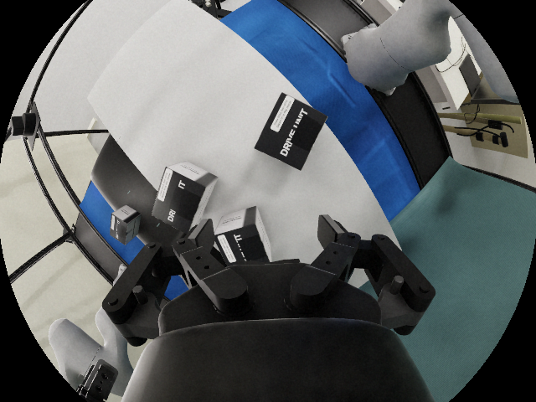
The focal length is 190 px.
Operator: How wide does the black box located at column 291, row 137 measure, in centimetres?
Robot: 4.6 centimetres
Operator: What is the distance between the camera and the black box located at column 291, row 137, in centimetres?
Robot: 15.6 centimetres
